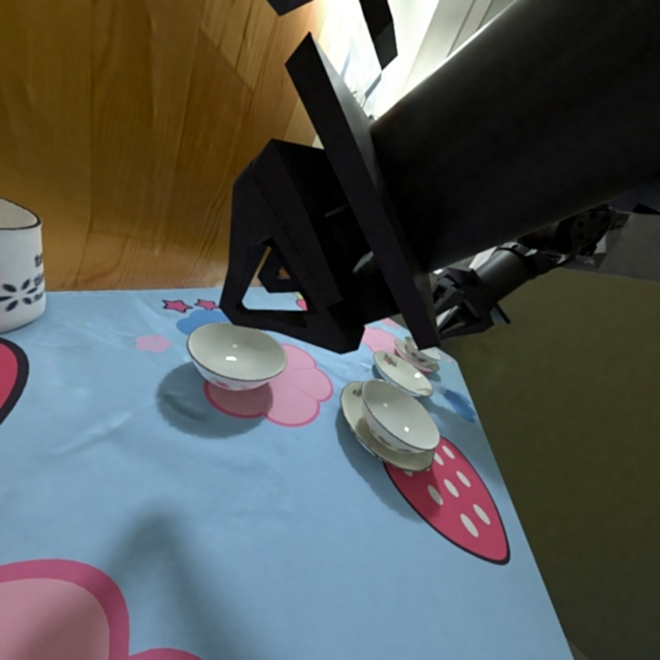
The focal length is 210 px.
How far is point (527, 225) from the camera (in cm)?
6.2
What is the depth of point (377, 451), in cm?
20.8
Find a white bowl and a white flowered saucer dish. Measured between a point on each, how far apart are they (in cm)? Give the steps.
White bowl: pixel (235, 354), depth ≈ 23.3 cm
White flowered saucer dish: pixel (390, 367), depth ≈ 40.2 cm
Gap across the image ≈ 22.3 cm
Depth gap = 40.2 − 23.3 = 16.9 cm
Distance = √(gap across the image² + depth gap²) = √(22.3² + 16.9²) = 28.0 cm
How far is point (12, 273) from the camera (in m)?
0.146
